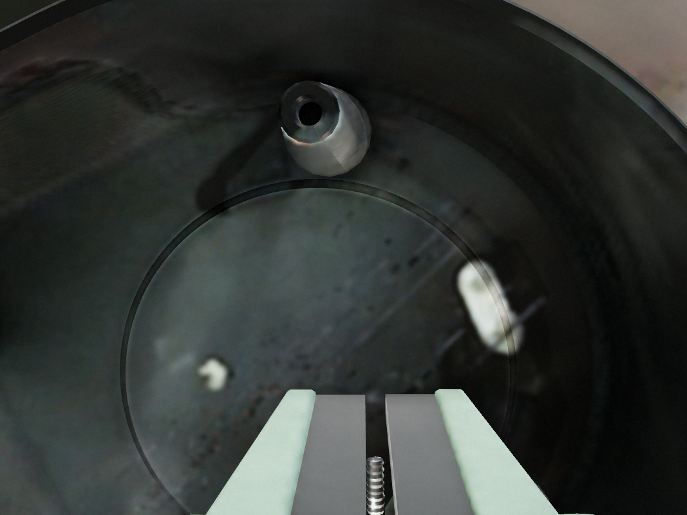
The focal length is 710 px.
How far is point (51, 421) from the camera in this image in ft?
0.538

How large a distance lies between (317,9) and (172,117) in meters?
0.054

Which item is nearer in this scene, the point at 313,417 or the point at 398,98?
the point at 313,417

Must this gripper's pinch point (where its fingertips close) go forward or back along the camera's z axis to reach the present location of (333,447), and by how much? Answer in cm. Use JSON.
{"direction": "back", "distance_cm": 2.0}

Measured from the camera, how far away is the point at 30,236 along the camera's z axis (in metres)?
0.159

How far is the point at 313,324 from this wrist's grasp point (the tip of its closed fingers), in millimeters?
53

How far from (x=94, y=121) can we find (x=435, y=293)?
78mm

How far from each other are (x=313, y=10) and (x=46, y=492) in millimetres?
124

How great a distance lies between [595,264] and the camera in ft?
0.498

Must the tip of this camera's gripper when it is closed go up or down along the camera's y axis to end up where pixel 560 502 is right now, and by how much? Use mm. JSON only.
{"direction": "down", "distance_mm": 24}

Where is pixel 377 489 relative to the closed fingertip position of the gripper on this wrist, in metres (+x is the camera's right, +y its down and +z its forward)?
(0.000, 0.004, 0.000)

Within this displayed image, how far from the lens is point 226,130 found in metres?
0.155

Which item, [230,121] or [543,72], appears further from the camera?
[230,121]

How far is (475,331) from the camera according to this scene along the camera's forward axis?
157 millimetres

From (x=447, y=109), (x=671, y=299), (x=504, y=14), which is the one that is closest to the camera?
(x=504, y=14)

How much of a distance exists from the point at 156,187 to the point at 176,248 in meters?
0.014

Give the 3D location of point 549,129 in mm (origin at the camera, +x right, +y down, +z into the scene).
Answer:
(37, -23, 127)

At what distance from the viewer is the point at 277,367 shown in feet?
0.522

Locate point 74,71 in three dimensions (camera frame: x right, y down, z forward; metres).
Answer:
(-0.042, -0.029, 0.112)

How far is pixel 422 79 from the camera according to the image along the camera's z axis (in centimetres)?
13.9

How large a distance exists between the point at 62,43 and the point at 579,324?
0.117 m

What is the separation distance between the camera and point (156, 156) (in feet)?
0.511

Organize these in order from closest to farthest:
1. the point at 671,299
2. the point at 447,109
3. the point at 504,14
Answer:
the point at 504,14, the point at 671,299, the point at 447,109

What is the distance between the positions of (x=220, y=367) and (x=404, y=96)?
7.1 centimetres

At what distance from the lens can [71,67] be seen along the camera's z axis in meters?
0.110

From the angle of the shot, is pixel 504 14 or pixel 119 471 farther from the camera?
pixel 119 471

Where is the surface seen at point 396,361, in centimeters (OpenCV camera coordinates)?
(1.2, 2.3, 15.8)
